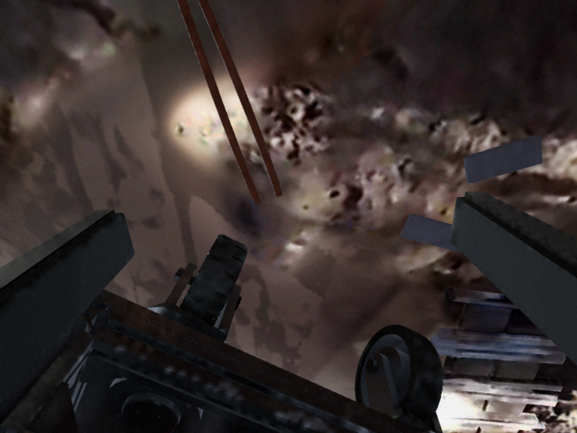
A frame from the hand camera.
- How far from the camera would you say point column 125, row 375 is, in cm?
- 23.5 centimetres
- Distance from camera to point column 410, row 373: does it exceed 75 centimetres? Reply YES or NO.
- NO
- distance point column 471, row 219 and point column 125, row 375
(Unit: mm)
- 258 millimetres
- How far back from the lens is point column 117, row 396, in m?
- 0.283 metres
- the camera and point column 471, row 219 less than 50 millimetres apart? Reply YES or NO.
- NO
